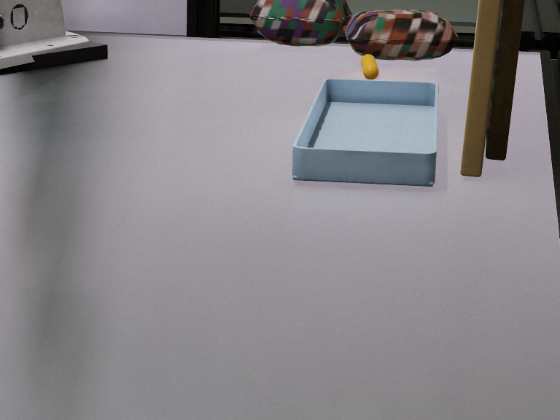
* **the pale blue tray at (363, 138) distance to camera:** 98 centimeters.
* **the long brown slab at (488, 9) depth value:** 86 centimeters.
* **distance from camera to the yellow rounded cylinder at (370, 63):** 121 centimeters.
